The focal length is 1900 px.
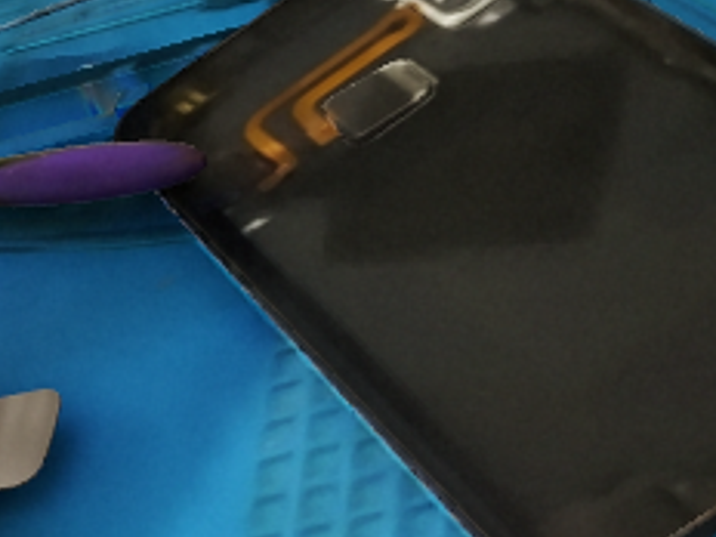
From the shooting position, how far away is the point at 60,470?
1.011 feet

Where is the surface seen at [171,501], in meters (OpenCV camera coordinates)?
(-0.029, 0.036, 0.294)

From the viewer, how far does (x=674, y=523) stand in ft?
0.823

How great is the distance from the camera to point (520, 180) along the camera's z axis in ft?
1.021

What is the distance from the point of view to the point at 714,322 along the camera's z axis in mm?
273

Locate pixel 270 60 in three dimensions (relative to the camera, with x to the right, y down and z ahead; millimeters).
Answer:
(-17, -40, 364)

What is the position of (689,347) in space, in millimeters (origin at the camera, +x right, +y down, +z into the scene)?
(47, 11, 272)

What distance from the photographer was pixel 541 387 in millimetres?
277

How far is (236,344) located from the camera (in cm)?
31.7

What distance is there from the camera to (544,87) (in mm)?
325

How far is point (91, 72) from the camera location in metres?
0.385

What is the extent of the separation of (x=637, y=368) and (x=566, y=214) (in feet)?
0.123

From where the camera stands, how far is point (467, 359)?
287mm
